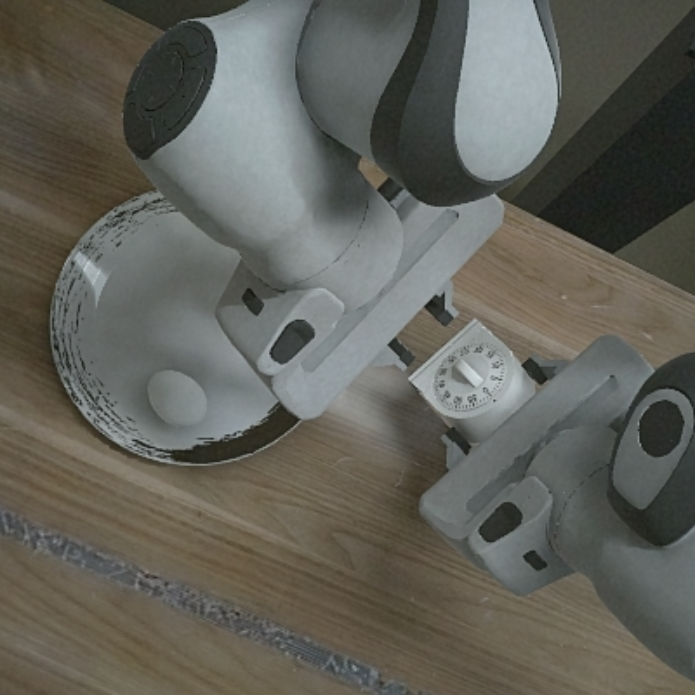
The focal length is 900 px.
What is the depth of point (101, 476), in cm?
79.4
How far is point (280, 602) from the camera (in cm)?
79.7
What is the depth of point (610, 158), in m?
1.190
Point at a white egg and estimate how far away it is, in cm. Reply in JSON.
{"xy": [186, 402], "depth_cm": 77.1}
